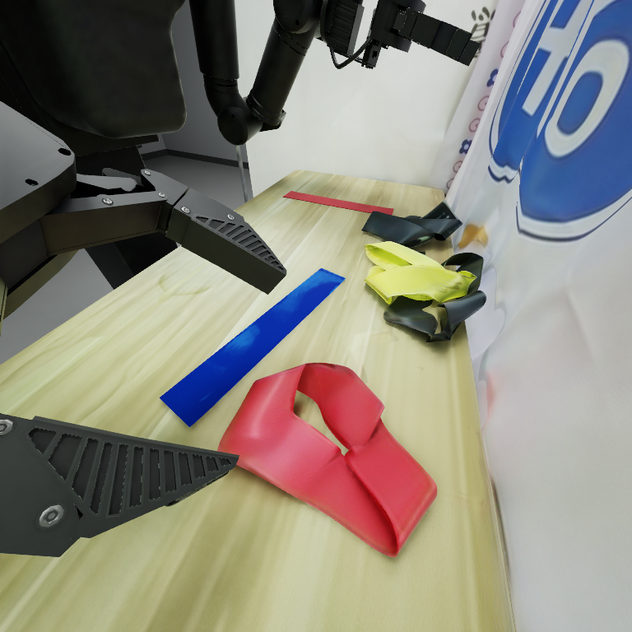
sensor-to-black resistance band at x=421, y=320 distance ... 33.0 cm
the red flat resistance band at x=309, y=199 distance to camera ... 64.2 cm
distant one of pixel x=617, y=83, the yellow resistance band at x=443, y=285 ... The yellow resistance band at x=443, y=285
